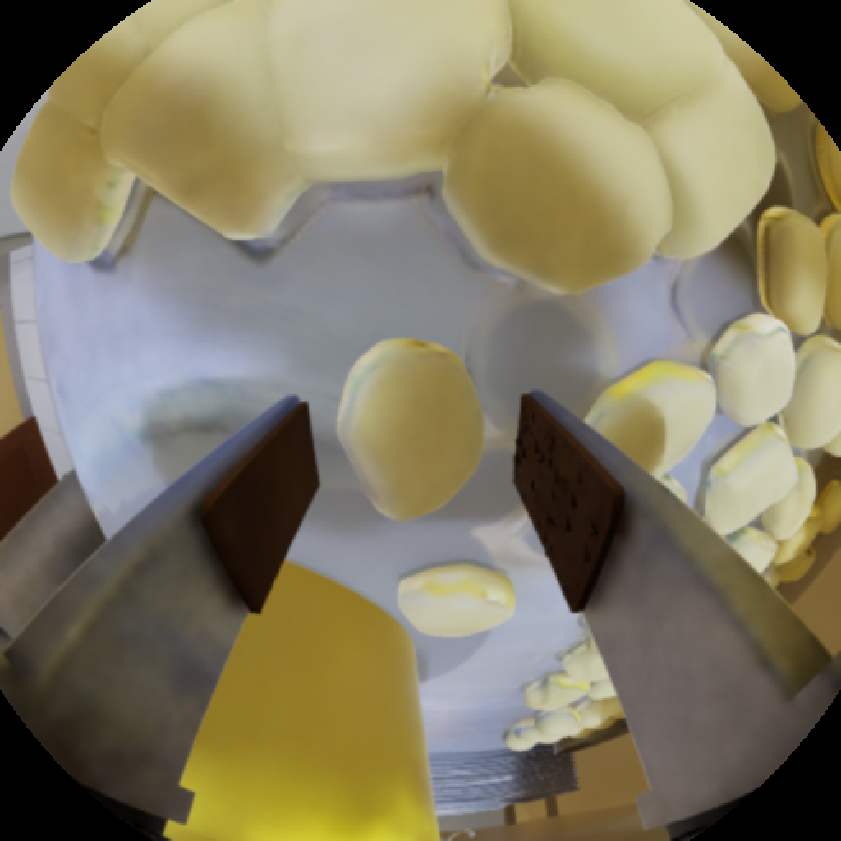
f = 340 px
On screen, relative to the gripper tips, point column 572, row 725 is lower.
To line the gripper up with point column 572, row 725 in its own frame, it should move 15.7 cm to the right and 33.6 cm down.
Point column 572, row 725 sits 37.2 cm from the gripper's fingertips.
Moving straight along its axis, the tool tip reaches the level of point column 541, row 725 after 3.6 cm.
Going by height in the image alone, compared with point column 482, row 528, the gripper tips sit higher.
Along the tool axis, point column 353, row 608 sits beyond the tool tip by 1.0 cm.
